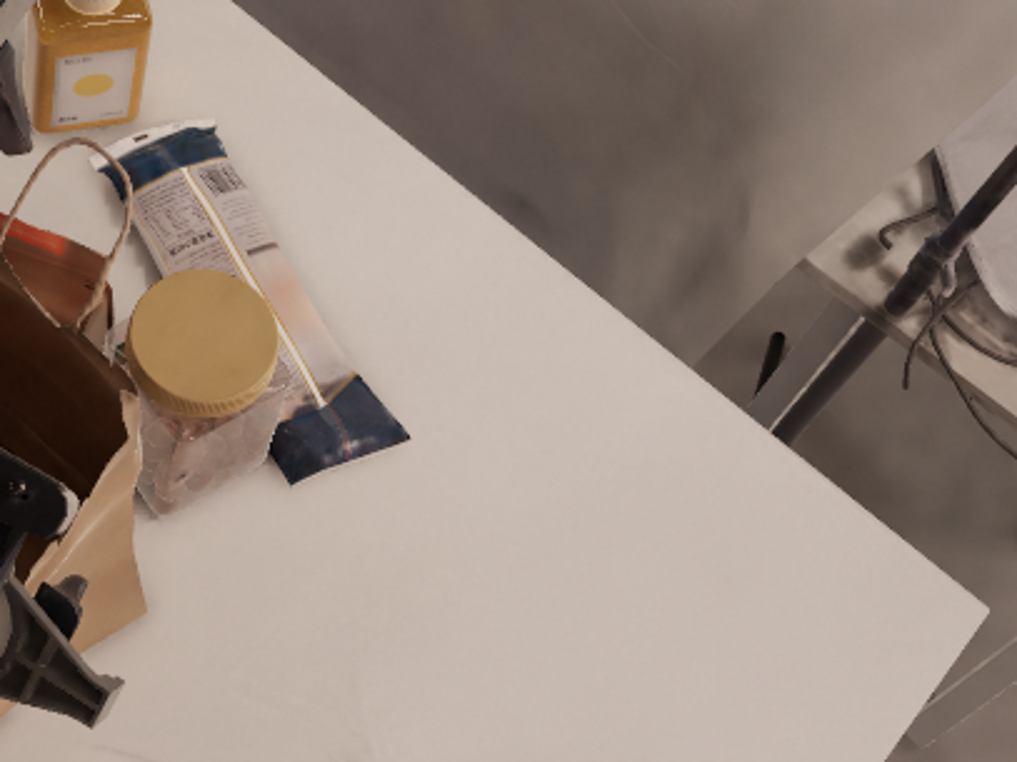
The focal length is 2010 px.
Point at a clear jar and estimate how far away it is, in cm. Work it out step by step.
Position in the image: (183, 363)
Endpoints: (124, 343), (279, 343)
Size in pixels = 279 - 124 = 155 px
Actual size: about 9.5 cm
Depth = focal length * actual size / size in pixels = 2010 * 9.5 / 155 = 123.2 cm
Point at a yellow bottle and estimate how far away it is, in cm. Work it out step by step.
Position in the image: (71, 48)
Endpoints: (24, 49), (149, 49)
Size in pixels = 149 - 24 = 125 px
Actual size: about 8.8 cm
Depth = focal length * actual size / size in pixels = 2010 * 8.8 / 125 = 141.5 cm
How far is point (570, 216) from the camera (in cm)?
203.6
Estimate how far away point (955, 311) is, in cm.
168.6
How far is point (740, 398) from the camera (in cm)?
232.1
